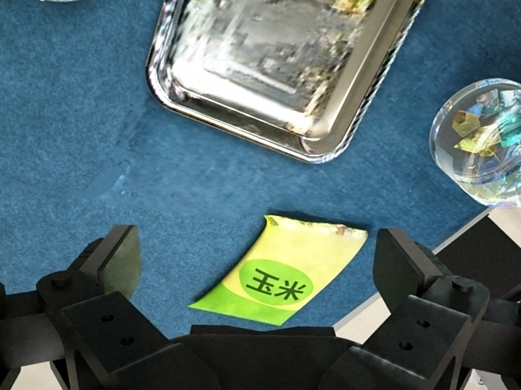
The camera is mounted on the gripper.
the yellow green snack bag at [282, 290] less than 150 mm from the end effector fingertips
Return a boolean.
=> False
Before approaching the surface at [362, 270], how far must I move horizontally and vertically to be lined up? Reply in plain English.
=> 130 mm to the right and 167 mm down.
On the wrist camera, does the arm need to shift up or down to be pointed dead at the surface at [423, 101]? Reply in plain English.
=> Up in the wrist-cam view.
how far in front of the tool tip is the surface at [423, 101], along the approach
Reply in plain English.
=> About 263 mm, forward only.
Please report the distance between the lens and the surface at [178, 180]. Reply in plain English.
=> About 427 mm from the camera.
How far do the fingertips need to slide left or right to match up with the surface at [178, 180]? Reply in plain English.
=> 74 mm to the left, roughly.
If the hand keeps moving straight where it points, how far until the fingertips are level with the surface at [362, 270]? Reply in plain English.
=> 296 mm.
Lateral shift needed to align the end effector with the surface at [423, 101]? Reply in plain English.
=> Probably 159 mm to the right.
